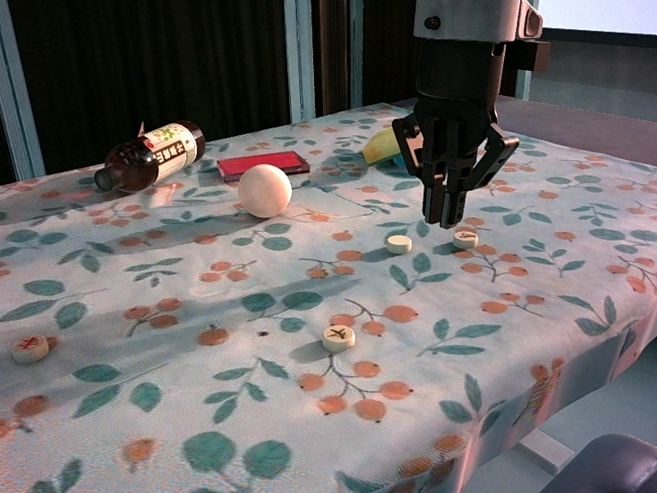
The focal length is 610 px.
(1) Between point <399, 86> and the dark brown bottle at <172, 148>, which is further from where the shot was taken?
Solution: point <399, 86>
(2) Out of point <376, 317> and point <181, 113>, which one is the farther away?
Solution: point <181, 113>
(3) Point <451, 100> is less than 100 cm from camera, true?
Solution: Yes
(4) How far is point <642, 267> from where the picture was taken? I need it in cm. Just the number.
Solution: 57.3
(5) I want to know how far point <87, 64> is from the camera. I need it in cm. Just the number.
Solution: 102.9
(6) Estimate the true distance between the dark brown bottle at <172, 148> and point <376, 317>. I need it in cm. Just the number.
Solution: 45.6
